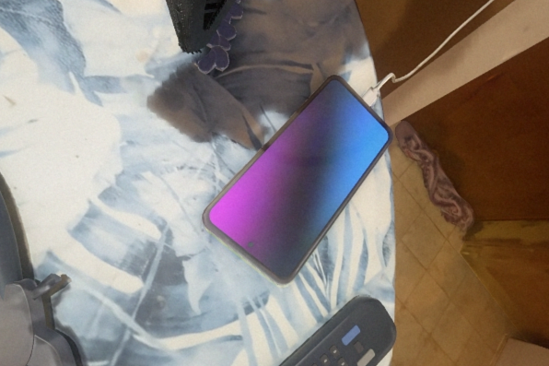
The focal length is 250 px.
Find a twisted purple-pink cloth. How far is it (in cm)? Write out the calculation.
Position in the image: (449, 206)
Opposite edges: (397, 124), (468, 228)
Size in the image = sqrt((468 - 397)^2 + (228 - 124)^2) = 126 px
Real size: about 63.4 cm
Depth = focal length * real size / size in the image = 250 * 63.4 / 126 = 125.8 cm
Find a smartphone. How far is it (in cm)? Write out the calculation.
Position in the image: (279, 188)
Opposite edges: (264, 144), (342, 211)
Size in the image = sqrt((342 - 264)^2 + (211 - 144)^2) = 103 px
Real size: about 7.7 cm
Depth = focal length * real size / size in the image = 250 * 7.7 / 103 = 18.7 cm
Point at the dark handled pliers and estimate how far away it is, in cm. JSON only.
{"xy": [17, 316], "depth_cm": 12.3}
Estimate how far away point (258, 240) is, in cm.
16.9
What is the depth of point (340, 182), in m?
0.20
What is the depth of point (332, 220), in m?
0.19
